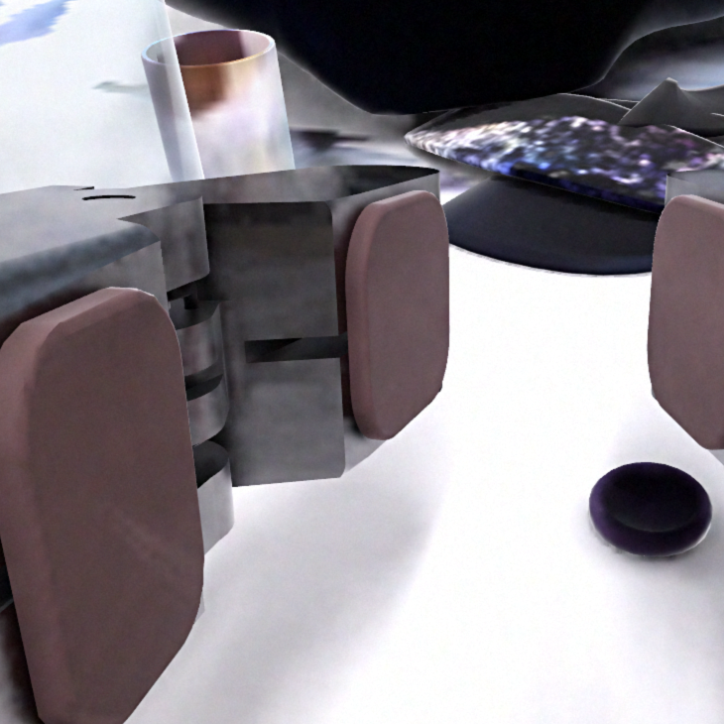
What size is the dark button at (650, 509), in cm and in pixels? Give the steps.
Actual span ≈ 2.2 cm
Endpoints: (588, 509), (713, 509)
Span in pixels = 713 - 588 = 125 px
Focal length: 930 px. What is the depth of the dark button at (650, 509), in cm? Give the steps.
Distance from the camera = focal length · actual span / span in pixels = 930 · 2.2 / 125 = 16.4 cm
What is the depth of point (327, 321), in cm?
10.6
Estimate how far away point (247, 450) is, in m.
0.109
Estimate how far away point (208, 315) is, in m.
0.095
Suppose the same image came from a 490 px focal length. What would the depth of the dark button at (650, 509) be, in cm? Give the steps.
Distance from the camera = focal length · actual span / span in pixels = 490 · 2.2 / 125 = 8.6 cm
